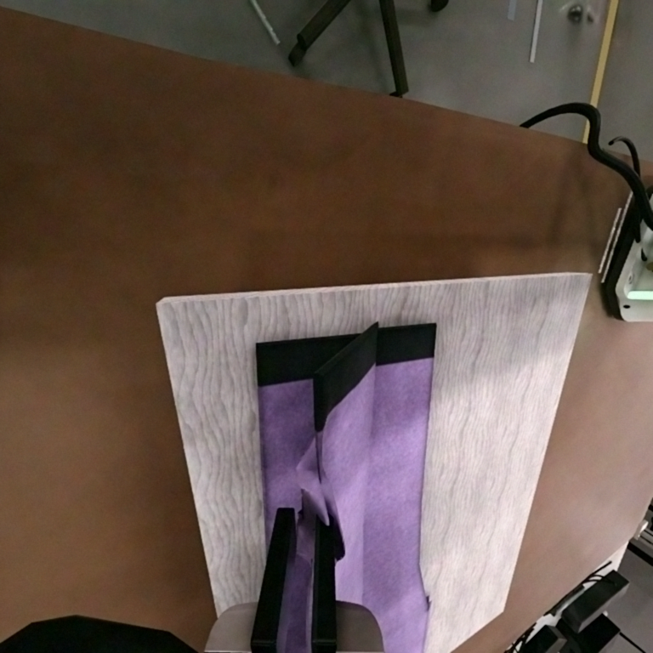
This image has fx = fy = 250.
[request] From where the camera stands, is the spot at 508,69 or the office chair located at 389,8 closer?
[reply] The office chair located at 389,8.
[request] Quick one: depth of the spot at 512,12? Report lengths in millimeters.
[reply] 1025 millimeters.
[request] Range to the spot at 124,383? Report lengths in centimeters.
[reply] 19.5 centimeters.
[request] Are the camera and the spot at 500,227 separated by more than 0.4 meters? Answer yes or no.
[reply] No.
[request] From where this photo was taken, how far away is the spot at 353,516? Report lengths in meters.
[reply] 0.162 meters.
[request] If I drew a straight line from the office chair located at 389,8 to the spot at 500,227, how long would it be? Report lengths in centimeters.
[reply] 93.2 centimeters.
